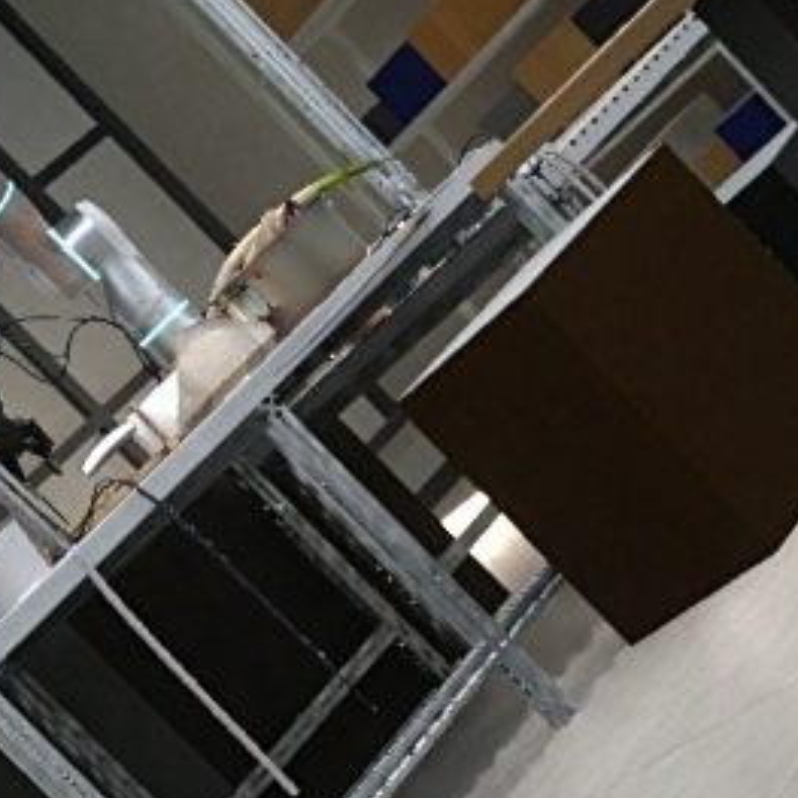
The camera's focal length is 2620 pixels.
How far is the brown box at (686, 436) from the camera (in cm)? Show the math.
Physical span ≈ 58.2 cm
Opposite edges: (524, 267), (785, 539)
Span in the image = √((785 − 524)² + (539 − 267)²) = 377 px
Distance from the camera = focal length × physical span ÷ span in the image = 2620 × 58.2 ÷ 377 = 404.5 cm
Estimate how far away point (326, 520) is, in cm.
555.2
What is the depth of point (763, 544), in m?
3.96
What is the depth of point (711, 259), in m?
4.13
